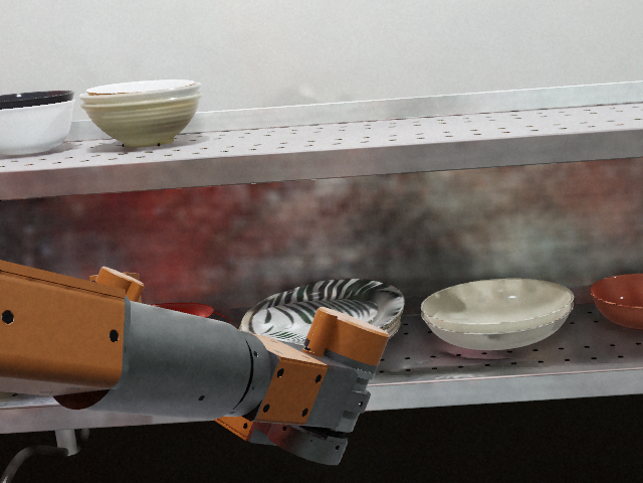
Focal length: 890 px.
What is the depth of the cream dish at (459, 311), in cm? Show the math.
Physical size ≈ 21.6 cm
Opposite edges: (421, 305), (569, 305)
Size in pixels = 569 - 421 = 148 px
Depth = focal length × physical size / size in pixels = 890 × 21.6 / 148 = 129.9 cm
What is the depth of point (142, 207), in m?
1.402
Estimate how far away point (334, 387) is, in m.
0.671
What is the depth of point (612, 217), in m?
1.404
